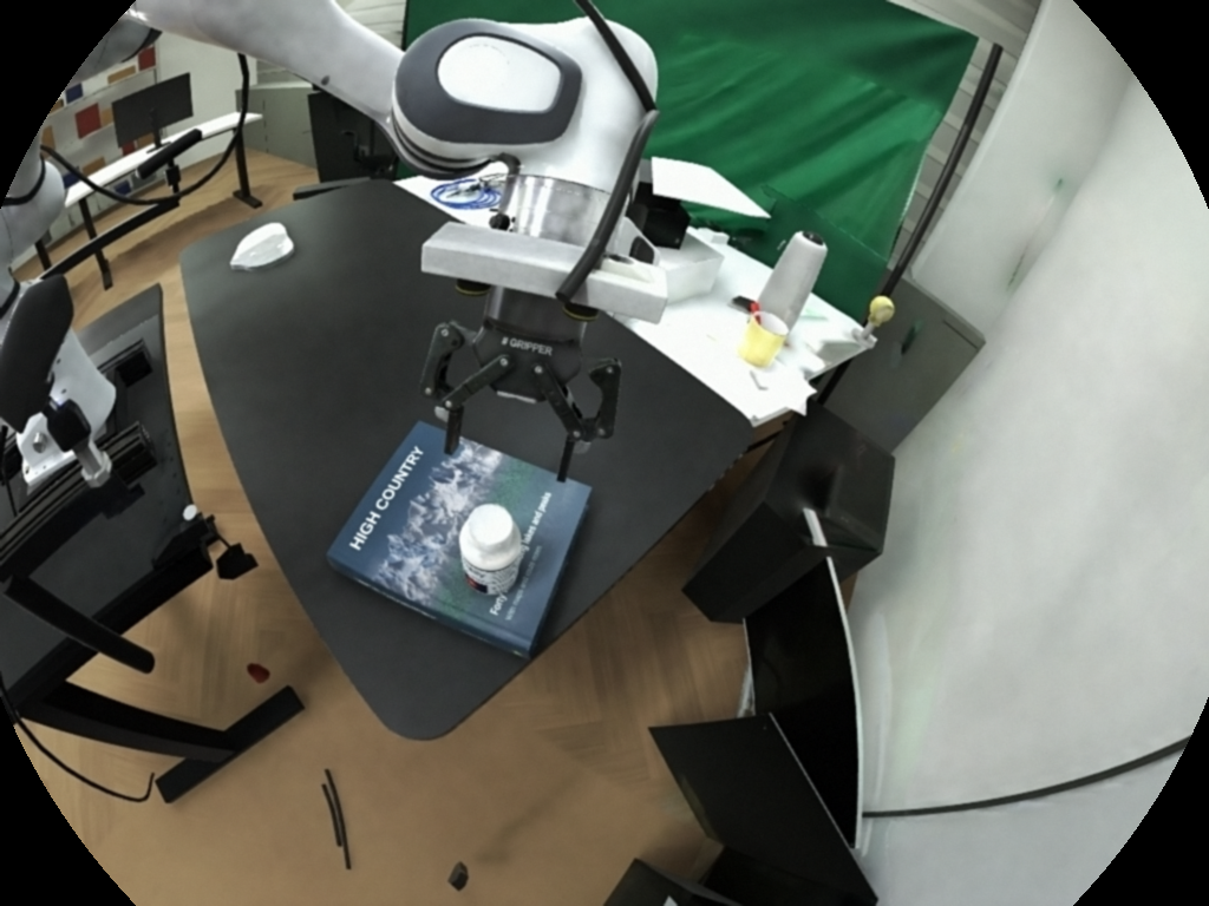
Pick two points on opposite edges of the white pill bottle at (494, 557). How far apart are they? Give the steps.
True size ≈ 5.2 cm
Endpoints: (461, 558), (519, 557)
Size in pixels = √((519 - 461)² + (558 - 557)²) = 58 px
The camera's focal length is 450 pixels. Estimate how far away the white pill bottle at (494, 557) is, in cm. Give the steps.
Depth = focal length · true size / size in pixels = 450 · 5.2 / 58 = 40.3 cm
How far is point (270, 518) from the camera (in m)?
0.446
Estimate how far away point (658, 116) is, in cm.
23.1
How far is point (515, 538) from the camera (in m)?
0.379
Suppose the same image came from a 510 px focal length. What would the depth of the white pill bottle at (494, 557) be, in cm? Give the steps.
Depth = focal length · true size / size in pixels = 510 · 5.2 / 58 = 45.7 cm
